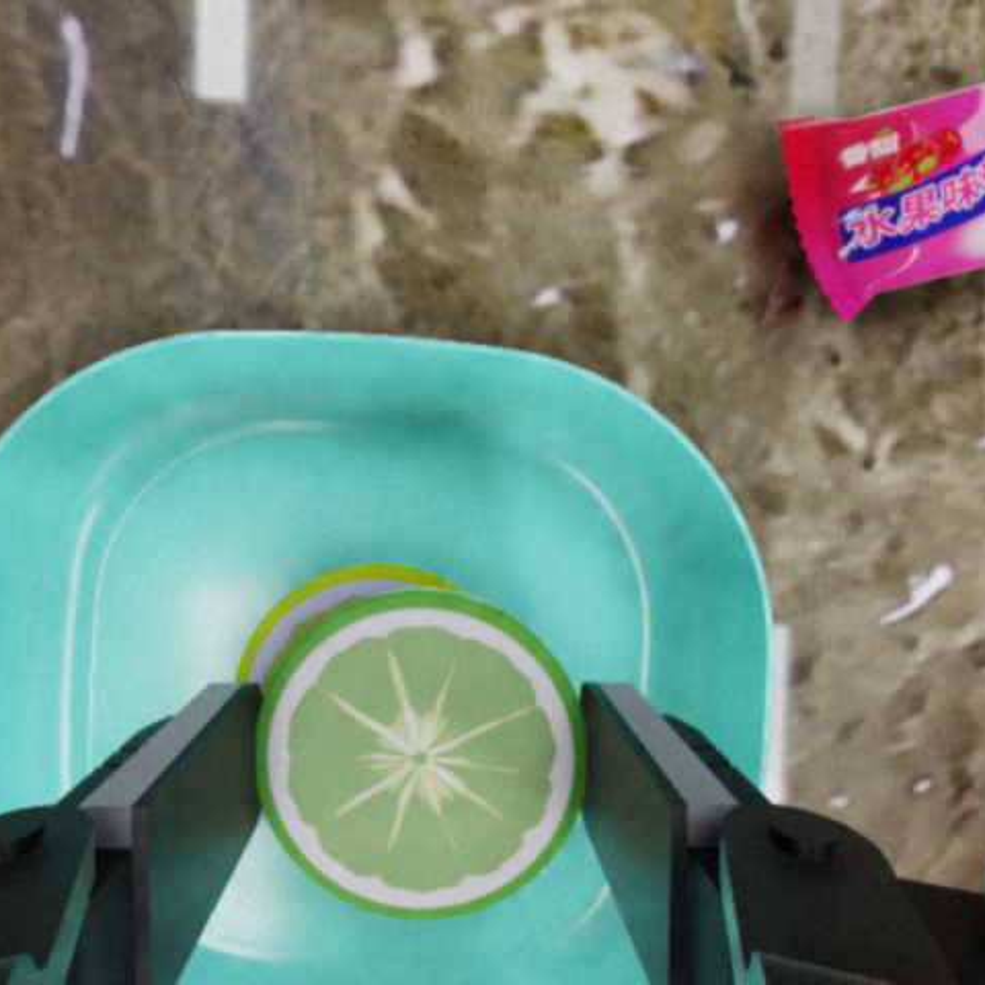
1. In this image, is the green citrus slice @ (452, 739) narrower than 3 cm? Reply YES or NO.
NO
